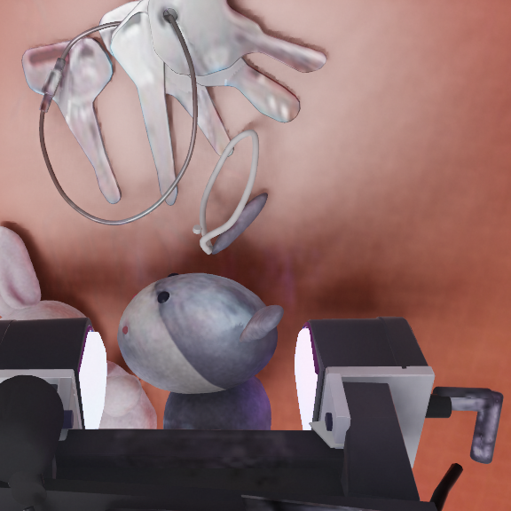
1. From the wrist camera's point of view, how high or low is the point at (x=145, y=53) relative to the gripper's aim? (in m) Leave out the unit. Positive means up.
+0.08
2. how far should the hand go to the side and up or down to be in front of the pink plush rabbit at pixel (x=12, y=291)
(in m) Leave out the unit. Count right and up as positive.
[-0.06, +0.00]
3. So is the point at (x=367, y=180) left of the fingers, or right of them?
right
4. In the direction the gripper is pointing, how far off is the point at (x=367, y=180)? (in m) Leave out the unit.
0.02
